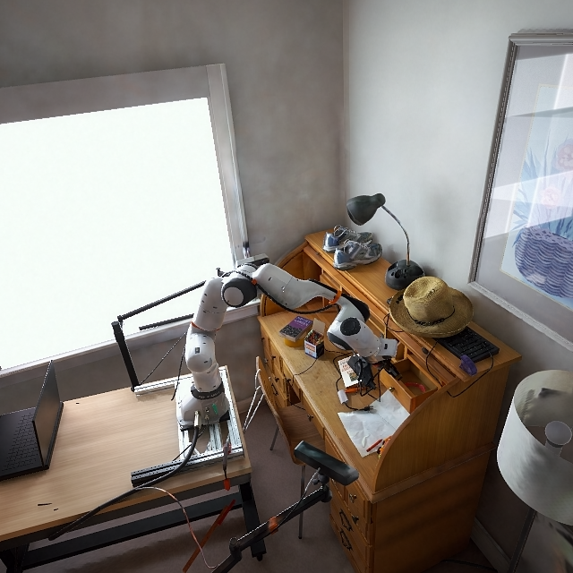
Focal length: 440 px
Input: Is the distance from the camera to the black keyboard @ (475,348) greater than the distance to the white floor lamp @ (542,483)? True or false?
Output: True.
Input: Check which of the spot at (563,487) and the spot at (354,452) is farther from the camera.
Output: The spot at (354,452).
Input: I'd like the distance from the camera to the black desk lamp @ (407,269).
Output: Approx. 1.82 m.
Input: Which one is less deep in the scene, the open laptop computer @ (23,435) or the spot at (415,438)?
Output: The spot at (415,438).
